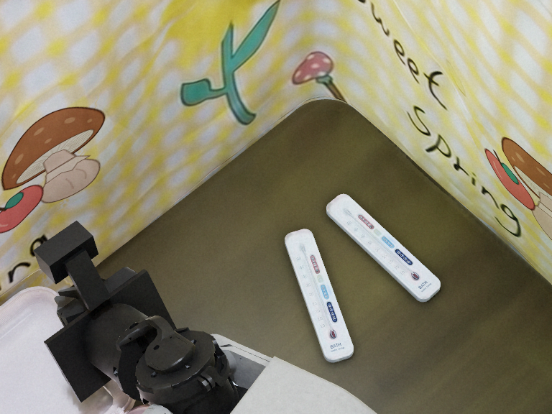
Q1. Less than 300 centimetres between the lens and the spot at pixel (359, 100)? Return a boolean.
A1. True

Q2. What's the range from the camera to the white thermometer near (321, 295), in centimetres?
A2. ~111.3 centimetres

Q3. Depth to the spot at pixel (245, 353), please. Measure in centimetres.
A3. ~84.3 centimetres

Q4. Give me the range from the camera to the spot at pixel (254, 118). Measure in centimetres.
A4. ~117.7 centimetres

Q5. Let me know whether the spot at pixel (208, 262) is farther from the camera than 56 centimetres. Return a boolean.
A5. True

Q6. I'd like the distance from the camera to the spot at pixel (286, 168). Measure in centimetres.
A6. ~119.5 centimetres

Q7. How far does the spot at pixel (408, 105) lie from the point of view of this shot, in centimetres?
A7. ~106.7 centimetres

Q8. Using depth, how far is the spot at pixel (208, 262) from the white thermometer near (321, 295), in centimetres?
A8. ~12.1 centimetres

